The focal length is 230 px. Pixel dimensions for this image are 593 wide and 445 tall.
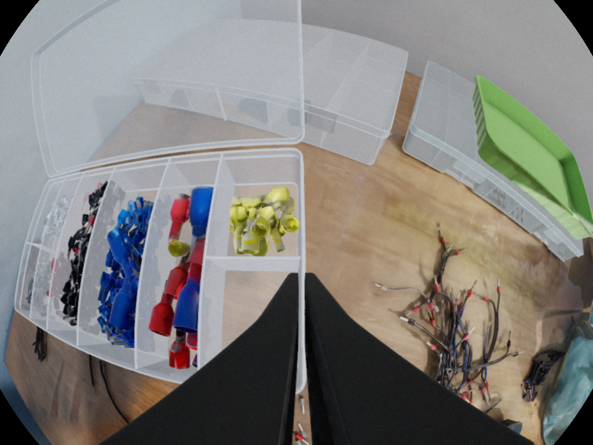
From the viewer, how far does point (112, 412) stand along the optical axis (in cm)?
12.4

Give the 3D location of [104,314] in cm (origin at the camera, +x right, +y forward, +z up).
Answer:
(-9.4, 8.1, -4.5)

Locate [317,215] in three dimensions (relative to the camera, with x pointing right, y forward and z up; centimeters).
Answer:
(1.9, 21.1, 0.7)

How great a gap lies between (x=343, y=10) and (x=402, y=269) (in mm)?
440

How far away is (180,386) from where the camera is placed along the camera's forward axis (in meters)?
0.023

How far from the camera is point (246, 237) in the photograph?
0.097 meters

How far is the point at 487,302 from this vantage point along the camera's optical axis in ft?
0.571

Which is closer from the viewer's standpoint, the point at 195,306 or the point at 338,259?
the point at 195,306

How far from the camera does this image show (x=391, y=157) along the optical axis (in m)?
0.240

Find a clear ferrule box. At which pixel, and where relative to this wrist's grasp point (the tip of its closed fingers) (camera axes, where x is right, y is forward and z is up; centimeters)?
[142,106], offset (-8.9, 2.1, 8.8)

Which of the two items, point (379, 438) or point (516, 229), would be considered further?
point (516, 229)

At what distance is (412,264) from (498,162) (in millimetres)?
148

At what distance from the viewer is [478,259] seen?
0.193m

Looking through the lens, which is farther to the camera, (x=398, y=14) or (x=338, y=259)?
(x=398, y=14)

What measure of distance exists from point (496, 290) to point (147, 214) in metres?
0.310

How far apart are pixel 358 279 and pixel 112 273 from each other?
0.176 meters

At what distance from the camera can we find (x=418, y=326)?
0.161 m

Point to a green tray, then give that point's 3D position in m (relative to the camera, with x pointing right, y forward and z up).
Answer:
[540,161], at (0.359, 0.202, 0.090)

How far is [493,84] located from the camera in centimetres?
21.8
